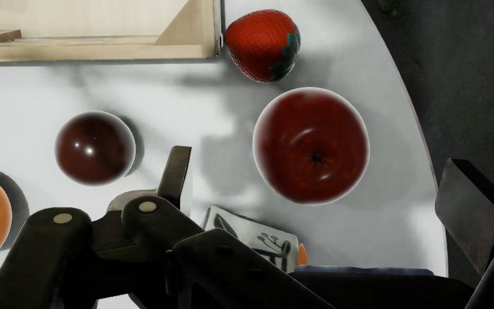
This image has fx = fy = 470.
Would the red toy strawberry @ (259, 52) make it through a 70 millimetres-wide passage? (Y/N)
Y.
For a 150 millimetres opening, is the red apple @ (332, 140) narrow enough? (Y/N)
Y.
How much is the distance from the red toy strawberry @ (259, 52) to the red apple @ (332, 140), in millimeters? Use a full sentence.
Between the red toy strawberry @ (259, 52) and the red apple @ (332, 140), the distance is 69 millimetres.
